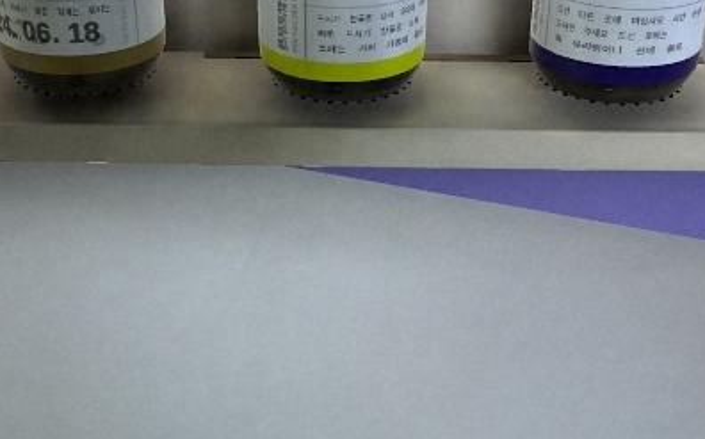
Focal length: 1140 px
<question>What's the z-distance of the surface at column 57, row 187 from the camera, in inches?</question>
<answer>7.7in</answer>
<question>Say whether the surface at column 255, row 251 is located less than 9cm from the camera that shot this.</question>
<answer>No</answer>
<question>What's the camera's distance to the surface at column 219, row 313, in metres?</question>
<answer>0.209m</answer>
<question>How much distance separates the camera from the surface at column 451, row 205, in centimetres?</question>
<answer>19.8cm</answer>
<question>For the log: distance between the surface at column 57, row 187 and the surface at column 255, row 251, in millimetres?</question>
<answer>36mm</answer>
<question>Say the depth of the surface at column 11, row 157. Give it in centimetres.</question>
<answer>16.2cm</answer>
